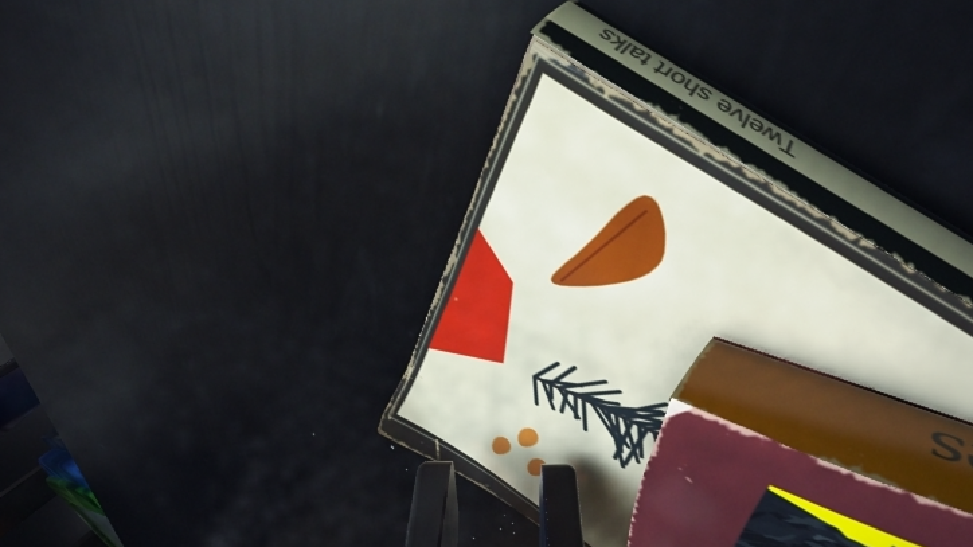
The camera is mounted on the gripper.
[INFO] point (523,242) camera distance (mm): 97
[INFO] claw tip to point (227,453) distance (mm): 215
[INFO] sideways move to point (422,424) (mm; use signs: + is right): -20
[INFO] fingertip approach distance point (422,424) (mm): 22
